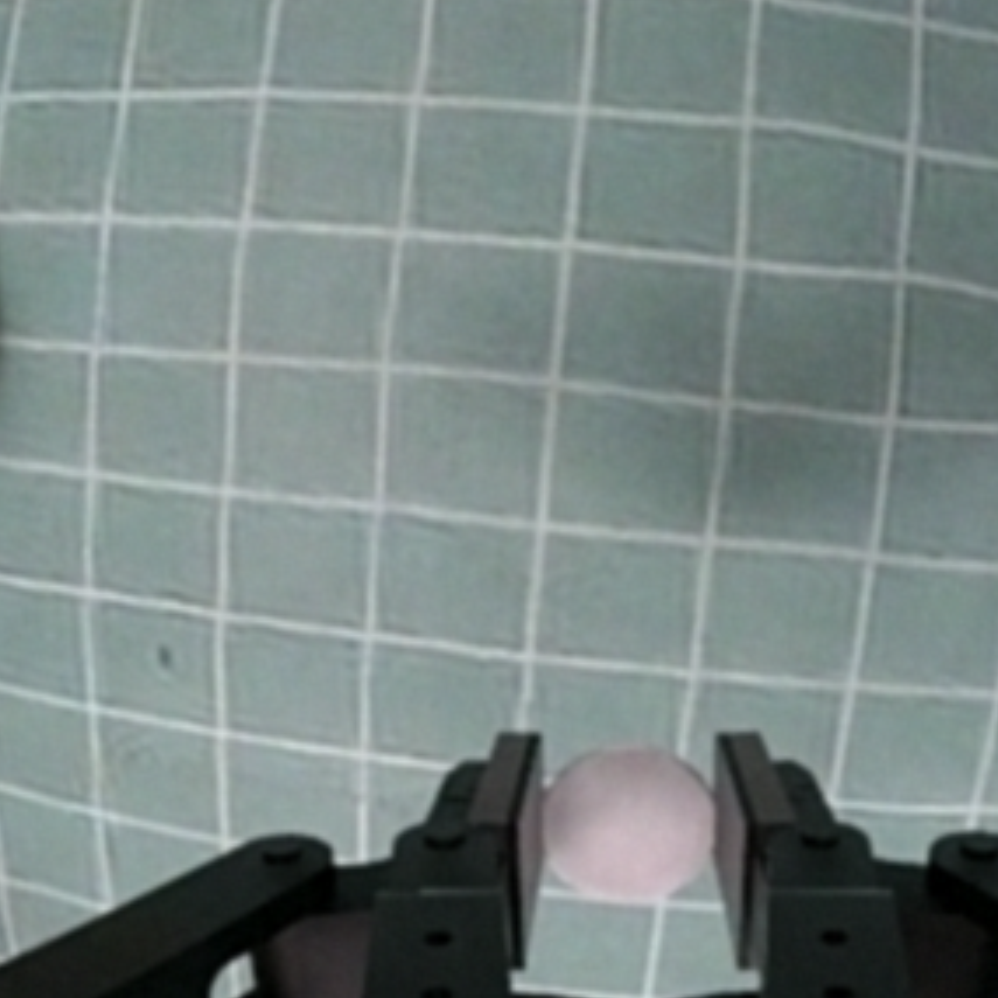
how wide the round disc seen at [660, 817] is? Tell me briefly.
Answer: roughly 1.1 in
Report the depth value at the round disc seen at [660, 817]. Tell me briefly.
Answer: About 5.9 in from the camera.
